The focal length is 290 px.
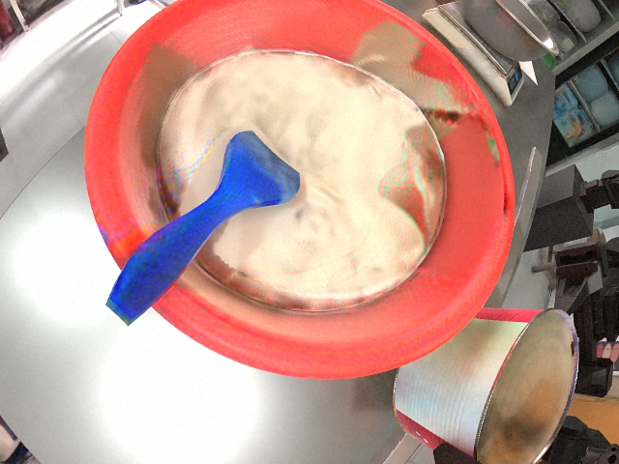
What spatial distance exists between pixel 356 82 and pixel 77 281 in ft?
1.135

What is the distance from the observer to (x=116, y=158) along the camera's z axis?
0.436ft

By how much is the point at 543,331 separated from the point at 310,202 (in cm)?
21.2

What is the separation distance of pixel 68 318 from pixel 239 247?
0.197m

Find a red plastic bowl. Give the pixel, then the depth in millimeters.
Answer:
(132,177), 153 millimeters

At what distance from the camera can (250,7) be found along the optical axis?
19.9 centimetres

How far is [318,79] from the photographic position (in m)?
0.260

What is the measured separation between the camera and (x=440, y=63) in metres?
0.229

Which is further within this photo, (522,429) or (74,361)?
(74,361)

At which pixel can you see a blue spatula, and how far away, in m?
(249, 173), 0.197 m

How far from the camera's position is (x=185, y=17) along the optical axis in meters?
0.163

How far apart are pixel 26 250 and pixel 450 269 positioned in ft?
1.330

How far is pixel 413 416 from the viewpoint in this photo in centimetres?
20.0

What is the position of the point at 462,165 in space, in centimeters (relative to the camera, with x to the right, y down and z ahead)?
(14.7, -6.4, 24.6)

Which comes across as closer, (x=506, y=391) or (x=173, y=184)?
(x=506, y=391)

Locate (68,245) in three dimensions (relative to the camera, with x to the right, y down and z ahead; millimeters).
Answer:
(-239, 13, 216)

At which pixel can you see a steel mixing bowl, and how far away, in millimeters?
(505, 23), 319 millimeters

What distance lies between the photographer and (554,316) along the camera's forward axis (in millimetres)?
166

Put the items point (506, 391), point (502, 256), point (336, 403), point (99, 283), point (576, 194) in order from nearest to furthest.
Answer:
point (506, 391), point (502, 256), point (99, 283), point (336, 403), point (576, 194)

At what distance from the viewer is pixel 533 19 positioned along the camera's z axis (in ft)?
1.232
